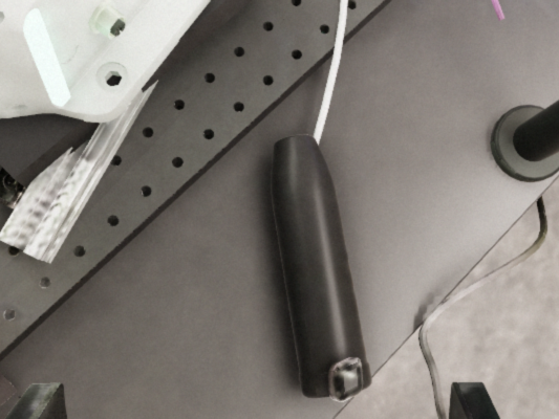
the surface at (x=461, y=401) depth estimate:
0.130 meters
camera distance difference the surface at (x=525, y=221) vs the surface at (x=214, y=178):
1.031 meters
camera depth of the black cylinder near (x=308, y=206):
0.357 meters
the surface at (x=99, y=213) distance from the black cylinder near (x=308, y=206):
0.122 meters
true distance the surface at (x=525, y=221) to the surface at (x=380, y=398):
0.520 meters
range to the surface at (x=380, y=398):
1.322 meters
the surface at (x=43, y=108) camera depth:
0.328 meters
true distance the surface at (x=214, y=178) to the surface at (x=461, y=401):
0.283 meters
